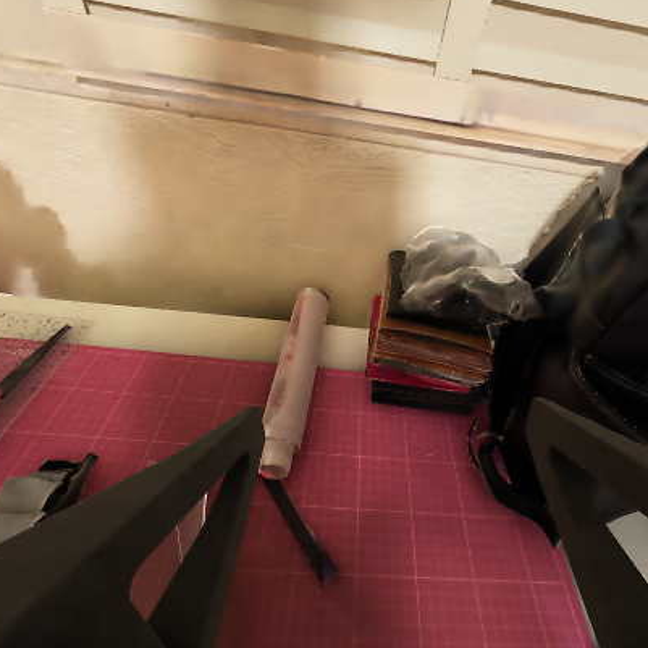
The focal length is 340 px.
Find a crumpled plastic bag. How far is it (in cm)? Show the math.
Pixel: (443, 272)
Edge pixels: (463, 323), (483, 242)
Size in pixels = √((483 - 463)² + (323 - 242)²) = 83 px
Real size ≈ 8.6 cm
Depth = focal length × real size / size in pixels = 340 × 8.6 / 83 = 35.2 cm
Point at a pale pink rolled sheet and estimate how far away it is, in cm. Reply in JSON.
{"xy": [296, 375], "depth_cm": 36.0}
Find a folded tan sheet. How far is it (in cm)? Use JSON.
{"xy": [411, 333], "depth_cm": 32.2}
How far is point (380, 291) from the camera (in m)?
0.490
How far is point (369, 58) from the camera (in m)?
0.302
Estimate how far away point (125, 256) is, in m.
0.452
